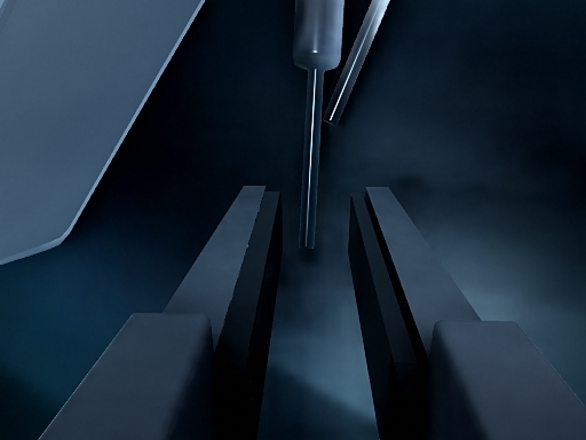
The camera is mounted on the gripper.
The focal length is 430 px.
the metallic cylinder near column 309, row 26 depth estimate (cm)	8.9
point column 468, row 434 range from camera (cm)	2.7
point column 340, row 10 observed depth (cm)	9.0
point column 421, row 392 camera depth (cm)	3.8
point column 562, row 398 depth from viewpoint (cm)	2.7
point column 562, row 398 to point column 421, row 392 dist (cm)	1.3
